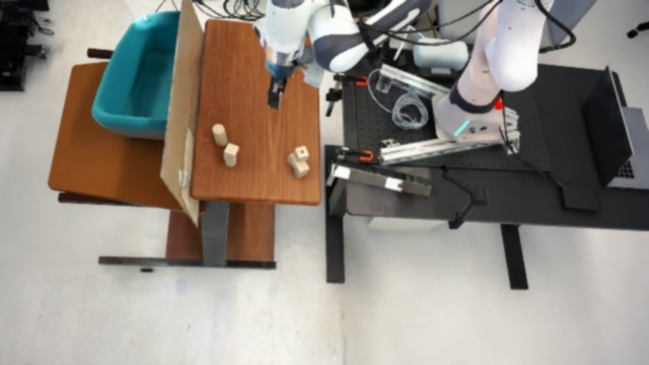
distance from camera to the laptop seen at (625,126): 1.64 meters
the coiled grey cable seen at (410,100) distance from viewpoint: 1.77 meters
viewer distance to the tan panel seen at (187,171): 1.52 meters
range to the point at (505,246): 2.42 meters
shallower of the point at (485,22) and the point at (590,2): the point at (485,22)
